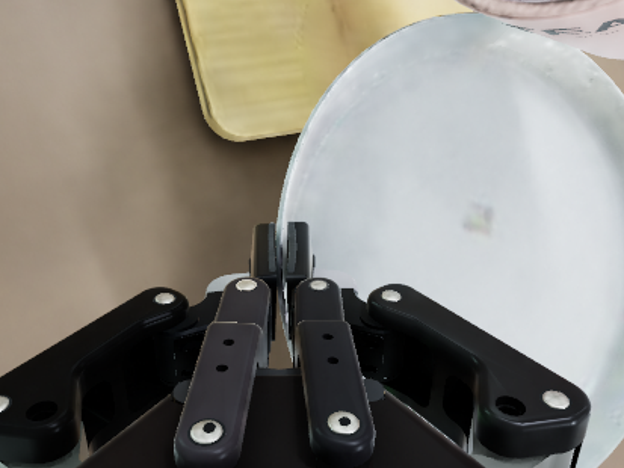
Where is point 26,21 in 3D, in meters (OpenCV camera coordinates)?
(-0.112, -0.083, 0.258)

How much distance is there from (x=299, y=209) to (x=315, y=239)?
0.012 meters

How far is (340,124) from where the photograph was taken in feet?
0.788

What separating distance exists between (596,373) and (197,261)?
0.175 metres

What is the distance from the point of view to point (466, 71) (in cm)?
26.5

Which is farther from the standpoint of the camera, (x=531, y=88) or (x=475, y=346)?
(x=531, y=88)

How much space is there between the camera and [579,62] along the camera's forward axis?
27.1 cm

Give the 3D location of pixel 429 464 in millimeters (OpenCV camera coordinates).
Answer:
(22, 43, 125)

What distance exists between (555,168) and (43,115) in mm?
210

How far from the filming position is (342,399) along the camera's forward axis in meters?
0.130

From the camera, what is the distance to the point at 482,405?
0.136 meters

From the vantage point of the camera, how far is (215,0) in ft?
0.932

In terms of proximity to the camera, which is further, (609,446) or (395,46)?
(609,446)

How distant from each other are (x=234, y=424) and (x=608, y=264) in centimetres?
22.2

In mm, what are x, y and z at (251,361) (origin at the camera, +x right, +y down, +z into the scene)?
(-13, 27, 143)

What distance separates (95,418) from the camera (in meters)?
0.160

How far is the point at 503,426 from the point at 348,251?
11.5cm

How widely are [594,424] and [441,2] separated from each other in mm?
214

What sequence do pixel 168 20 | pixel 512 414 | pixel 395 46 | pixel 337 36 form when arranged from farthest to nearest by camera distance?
1. pixel 337 36
2. pixel 168 20
3. pixel 395 46
4. pixel 512 414

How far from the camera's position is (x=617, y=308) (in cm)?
29.4

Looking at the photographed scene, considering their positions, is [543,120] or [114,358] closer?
[114,358]

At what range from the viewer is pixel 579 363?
0.283 m

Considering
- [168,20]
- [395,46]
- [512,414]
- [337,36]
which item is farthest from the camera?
[337,36]
